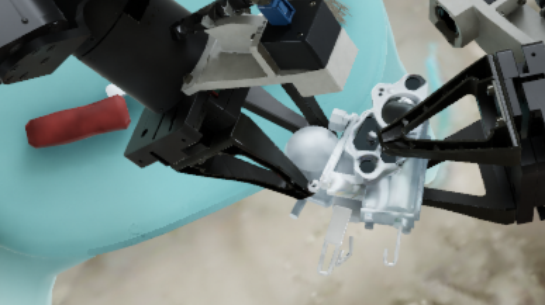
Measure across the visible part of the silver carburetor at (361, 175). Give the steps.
Physical size ≈ 6.8 cm
Endpoints: (308, 180), (426, 169)
Apparent size = √((426 − 308)² + (180 − 169)²) = 119 px
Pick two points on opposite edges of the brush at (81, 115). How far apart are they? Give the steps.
Physical size ≈ 6.6 cm
Endpoints: (25, 130), (126, 104)
Apparent size = √((126 − 25)² + (130 − 104)²) = 104 px
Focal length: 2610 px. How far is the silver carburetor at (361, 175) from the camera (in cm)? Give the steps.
Depth = focal length × physical size / apparent size = 2610 × 6.8 / 119 = 149.1 cm
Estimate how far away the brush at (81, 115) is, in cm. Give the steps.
Depth = focal length × physical size / apparent size = 2610 × 6.6 / 104 = 165.6 cm
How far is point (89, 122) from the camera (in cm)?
166.6
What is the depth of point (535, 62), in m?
1.439
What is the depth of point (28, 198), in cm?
167.6
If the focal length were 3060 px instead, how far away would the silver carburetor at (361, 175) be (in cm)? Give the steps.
Depth = focal length × physical size / apparent size = 3060 × 6.8 / 119 = 174.9 cm
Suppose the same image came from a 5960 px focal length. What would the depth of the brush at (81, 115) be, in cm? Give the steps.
Depth = focal length × physical size / apparent size = 5960 × 6.6 / 104 = 378.2 cm
